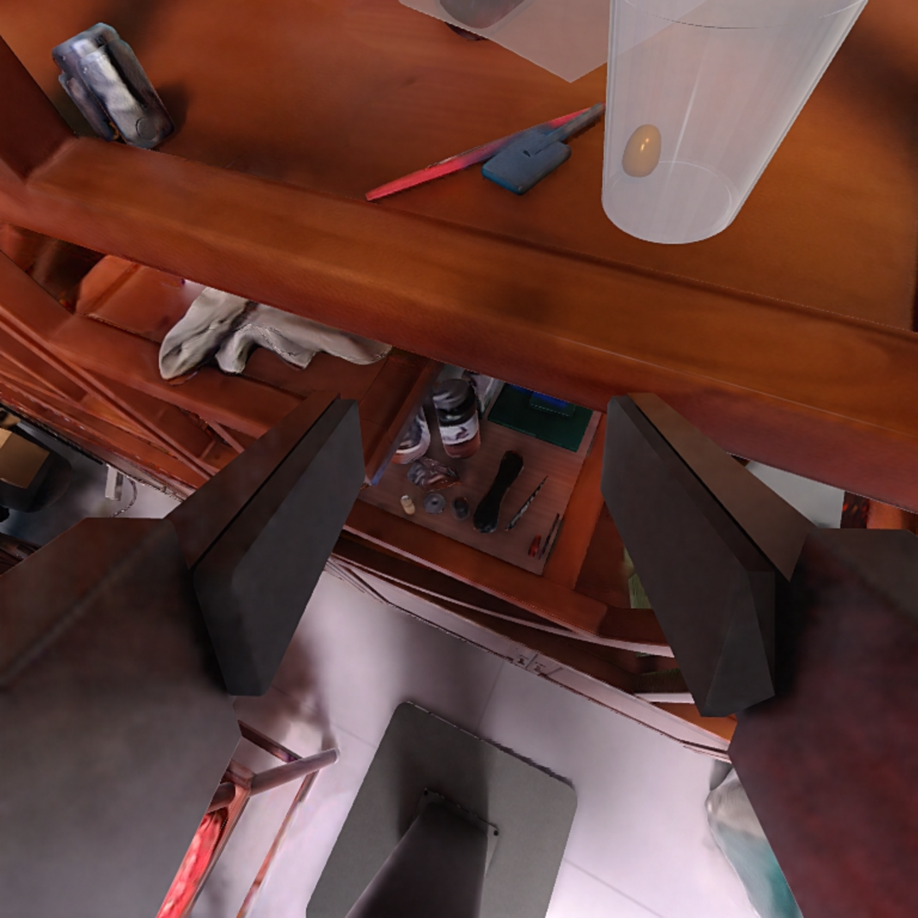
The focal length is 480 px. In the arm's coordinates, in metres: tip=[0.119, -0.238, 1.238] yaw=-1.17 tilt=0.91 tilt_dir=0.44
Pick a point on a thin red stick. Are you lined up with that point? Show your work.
Thin red stick: at (411, 178)
Where the gripper would land if lowered vertically: (501, 680)
Gap right in the image ≈ -0.024 m
Gap up in the image ≈ 0.115 m
Image right, in the arm's axes = (cos(yaw), sin(yaw)) = (cos(-1.17), sin(-1.17)) = (0.390, -0.921)
Image up, in the arm's axes = (-sin(yaw), cos(yaw)) = (0.921, 0.390)
Move = gap right × image right + gap up × image up = -0.024 × (0.390, -0.921) + 0.115 × (0.921, 0.390) = (0.097, 0.067) m
Target = tip + move = (0.119, -0.238) + (0.097, 0.067) = (0.216, -0.171) m
Length of the move = √(0.097² + 0.067²) = 0.118 m
Lined up (within 0.02 m)? 0.118 ≥ 0.02, so no
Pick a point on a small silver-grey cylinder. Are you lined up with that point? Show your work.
Small silver-grey cylinder: at (116, 103)
Where the gripper would land if lowered vertically: (501, 680)
Gap right in the image ≈ -0.127 m
Gap up in the image ≈ 0.143 m
Image right, in the arm's axes = (cos(yaw), sin(yaw)) = (cos(-1.17), sin(-1.17)) = (0.390, -0.921)
Image up, in the arm's axes = (-sin(yaw), cos(yaw)) = (0.921, 0.390)
Move = gap right × image right + gap up × image up = -0.127 × (0.390, -0.921) + 0.143 × (0.921, 0.390) = (0.082, 0.173) m
Target = tip + move = (0.119, -0.238) + (0.082, 0.173) = (0.201, -0.065) m
Length of the move = √(0.082² + 0.173²) = 0.191 m
Lined up (within 0.02 m)? 0.191 ≥ 0.02, so no
